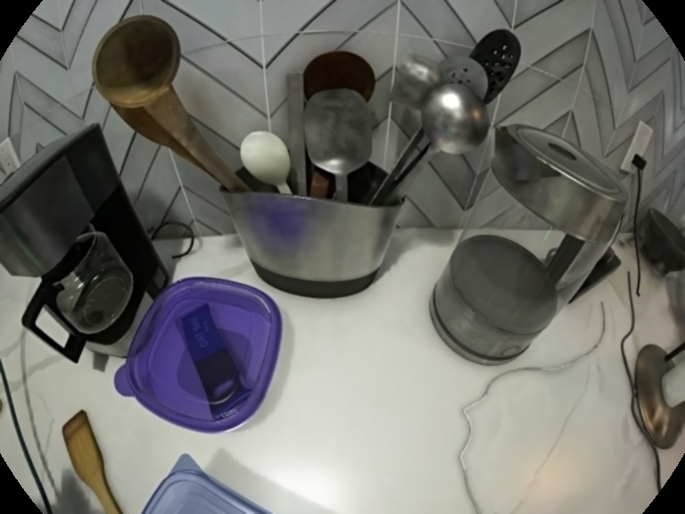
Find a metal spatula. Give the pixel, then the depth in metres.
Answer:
(330, 145), 0.283 metres

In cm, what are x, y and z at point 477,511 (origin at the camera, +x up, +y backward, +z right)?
(-25.0, -15.9, 13.3)

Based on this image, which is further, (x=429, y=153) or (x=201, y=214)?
(x=201, y=214)

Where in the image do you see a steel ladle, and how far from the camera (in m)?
(462, 117), 0.193 m

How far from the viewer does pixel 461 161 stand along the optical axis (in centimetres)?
35.4

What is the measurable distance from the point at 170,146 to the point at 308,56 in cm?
17.8

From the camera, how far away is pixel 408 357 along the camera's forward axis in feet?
0.954

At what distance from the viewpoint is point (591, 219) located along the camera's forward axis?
132 millimetres

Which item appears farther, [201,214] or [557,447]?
[201,214]

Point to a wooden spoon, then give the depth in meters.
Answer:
(143,55), 0.130 meters

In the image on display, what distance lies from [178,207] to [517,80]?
1.757 ft

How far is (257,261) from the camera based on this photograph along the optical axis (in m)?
0.328

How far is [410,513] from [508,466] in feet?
0.382

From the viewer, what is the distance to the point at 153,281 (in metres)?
0.310

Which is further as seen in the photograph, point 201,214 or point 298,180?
point 201,214

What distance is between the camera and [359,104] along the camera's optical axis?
24.9 cm

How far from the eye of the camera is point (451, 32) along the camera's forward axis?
0.222 m

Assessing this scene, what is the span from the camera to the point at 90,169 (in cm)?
18.3

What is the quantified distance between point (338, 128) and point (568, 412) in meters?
0.447

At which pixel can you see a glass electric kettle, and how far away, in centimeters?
(553, 248), 16.0 centimeters

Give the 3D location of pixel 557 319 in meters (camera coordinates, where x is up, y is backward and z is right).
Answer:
(-0.094, -0.316, 0.328)

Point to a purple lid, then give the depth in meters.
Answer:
(185, 371), 0.222 meters

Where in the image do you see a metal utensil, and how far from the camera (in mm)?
(408,91), 209 mm
